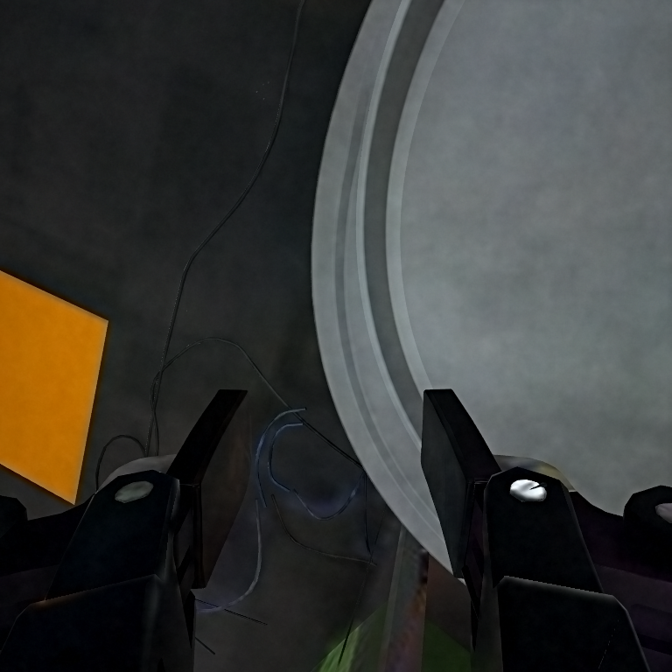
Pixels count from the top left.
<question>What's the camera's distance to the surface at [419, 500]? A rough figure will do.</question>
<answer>18 cm</answer>
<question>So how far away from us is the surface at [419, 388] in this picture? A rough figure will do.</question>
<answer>18 cm</answer>
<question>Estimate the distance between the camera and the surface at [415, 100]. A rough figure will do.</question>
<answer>15 cm</answer>
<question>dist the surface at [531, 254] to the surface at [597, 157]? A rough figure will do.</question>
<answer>4 cm</answer>
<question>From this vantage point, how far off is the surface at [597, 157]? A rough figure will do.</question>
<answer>14 cm</answer>
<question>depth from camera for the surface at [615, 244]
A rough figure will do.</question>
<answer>15 cm</answer>
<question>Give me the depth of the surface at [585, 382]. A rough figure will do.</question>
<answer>16 cm</answer>
